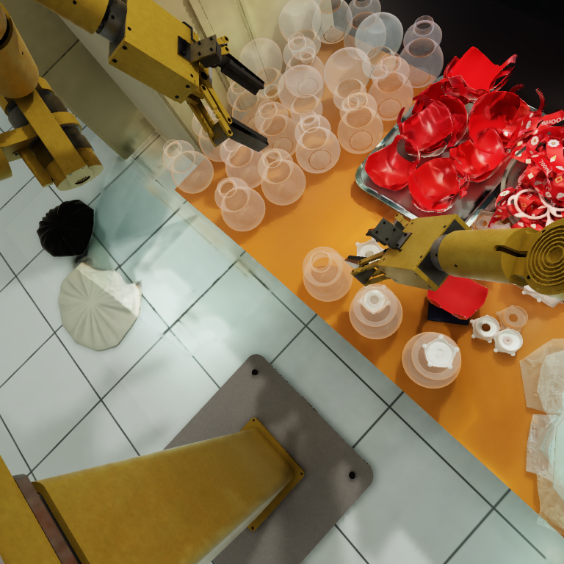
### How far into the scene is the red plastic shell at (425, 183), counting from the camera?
805 millimeters.

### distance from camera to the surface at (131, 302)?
1259 millimeters.

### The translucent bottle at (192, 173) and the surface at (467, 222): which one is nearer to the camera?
The surface at (467, 222).

